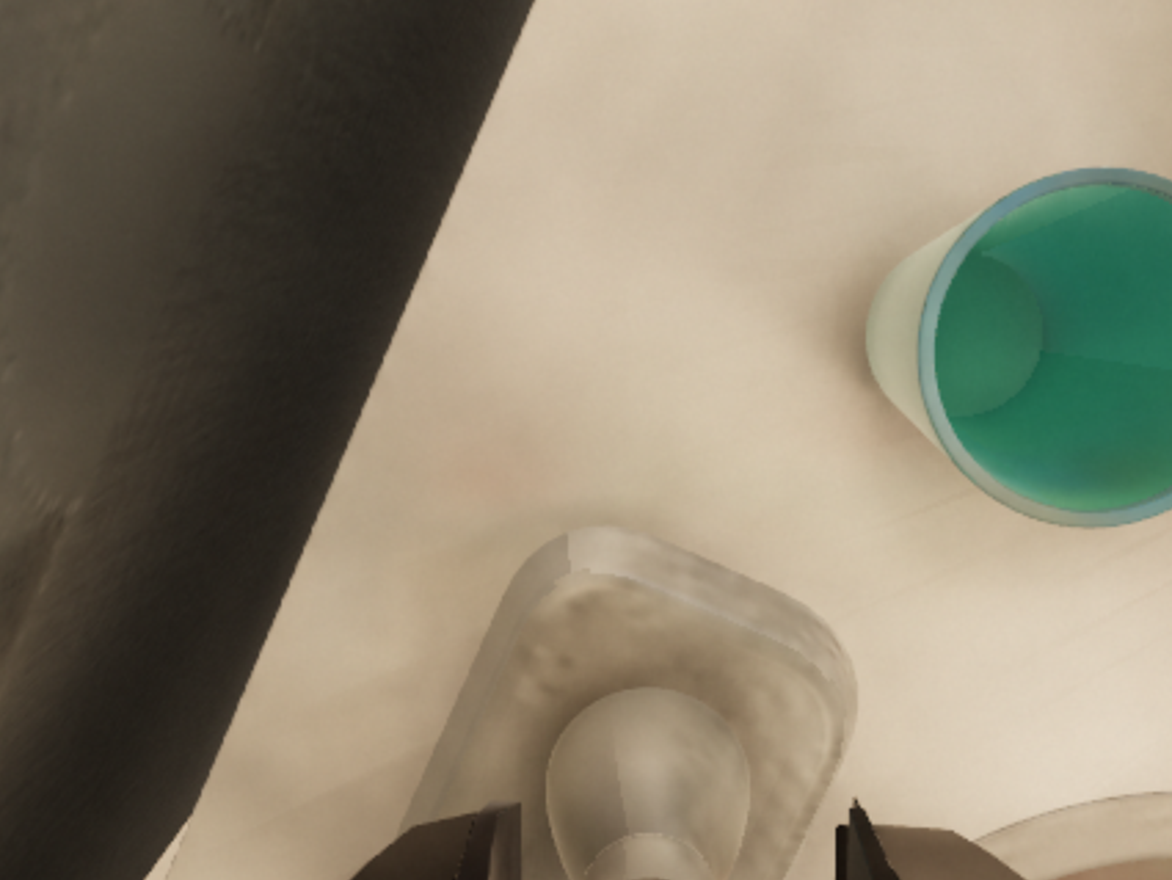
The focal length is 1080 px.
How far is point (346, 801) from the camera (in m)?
0.179
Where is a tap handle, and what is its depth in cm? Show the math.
Location: (679, 779)
Endpoints: (546, 786), (749, 786)
Span in the image = 749 - 546 = 203 px
Physical span ≈ 2.8 cm
Distance from the camera = focal length · physical span / span in the image = 1080 · 2.8 / 203 = 14.9 cm
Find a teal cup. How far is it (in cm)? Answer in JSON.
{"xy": [1145, 337], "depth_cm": 14.3}
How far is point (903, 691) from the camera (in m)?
0.179
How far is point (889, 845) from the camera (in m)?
0.114
